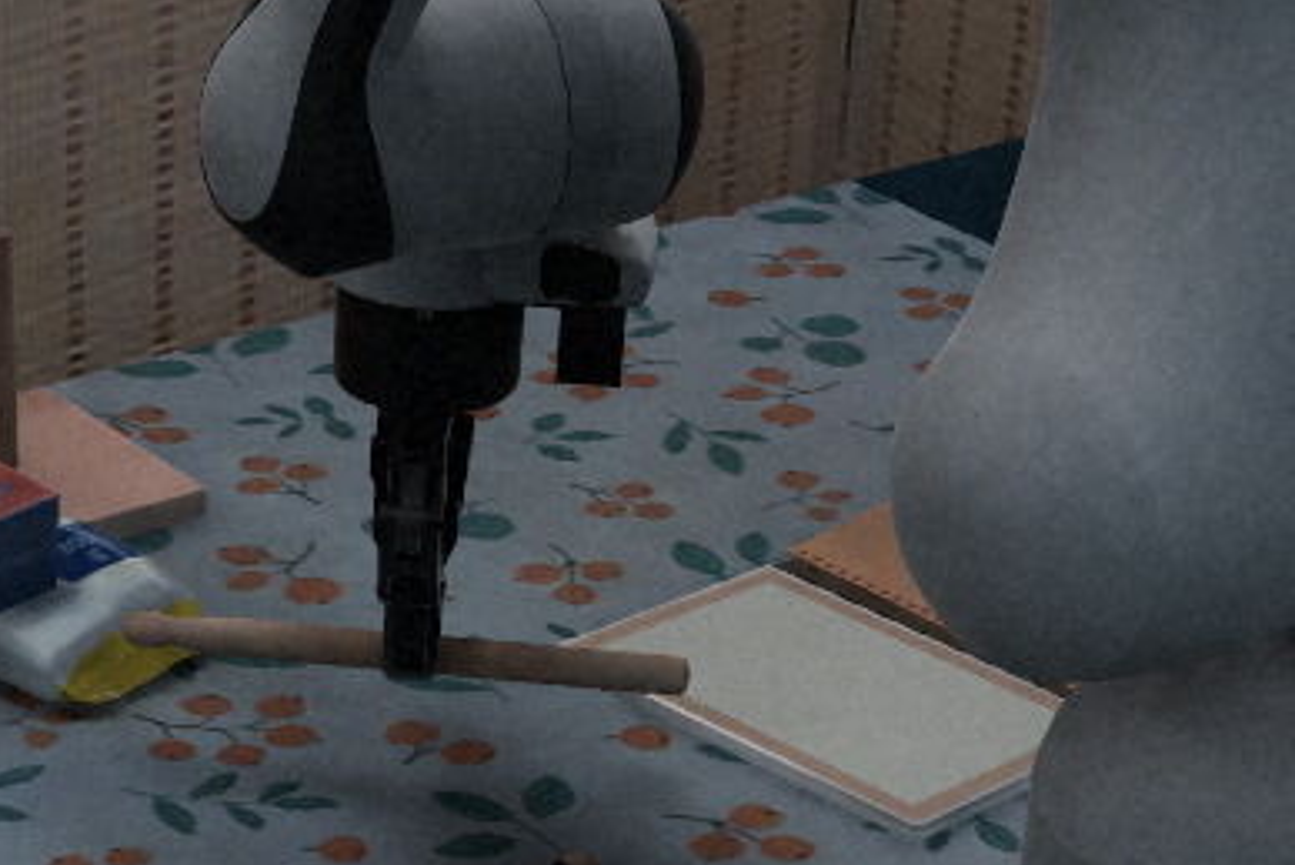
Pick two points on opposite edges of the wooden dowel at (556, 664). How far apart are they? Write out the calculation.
Physical size ≈ 10.4 cm
Opposite edges: (437, 655), (690, 676)
Apparent size = √((690 - 437)² + (676 - 655)²) = 254 px
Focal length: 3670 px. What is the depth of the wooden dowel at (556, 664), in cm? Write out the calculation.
Distance = focal length × physical size / apparent size = 3670 × 10.4 / 254 = 150.3 cm
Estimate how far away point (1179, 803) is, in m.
1.041
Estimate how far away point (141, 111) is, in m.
2.114
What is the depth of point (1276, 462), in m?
0.944
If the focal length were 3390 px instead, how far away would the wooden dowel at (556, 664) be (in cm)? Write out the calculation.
Distance = focal length × physical size / apparent size = 3390 × 10.4 / 254 = 138.8 cm
